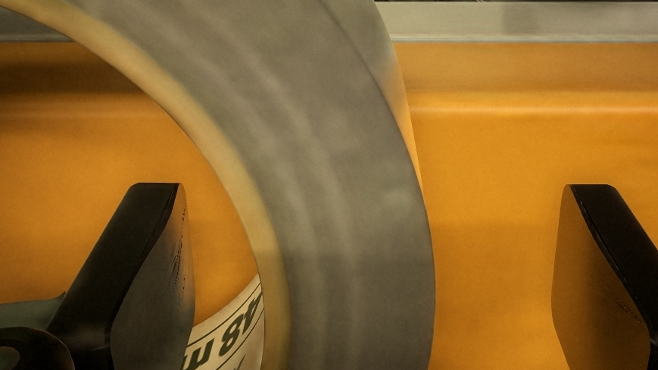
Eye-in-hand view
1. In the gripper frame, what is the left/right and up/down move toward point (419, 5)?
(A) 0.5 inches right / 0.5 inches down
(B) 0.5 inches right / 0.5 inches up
B
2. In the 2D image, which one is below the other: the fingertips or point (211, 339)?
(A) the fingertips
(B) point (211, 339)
B
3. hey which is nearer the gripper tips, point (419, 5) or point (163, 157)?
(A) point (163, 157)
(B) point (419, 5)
A
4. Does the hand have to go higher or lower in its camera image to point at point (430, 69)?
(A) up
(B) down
A
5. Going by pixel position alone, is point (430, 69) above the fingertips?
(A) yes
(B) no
A
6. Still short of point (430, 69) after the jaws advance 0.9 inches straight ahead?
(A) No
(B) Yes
B
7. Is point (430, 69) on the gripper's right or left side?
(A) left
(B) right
B
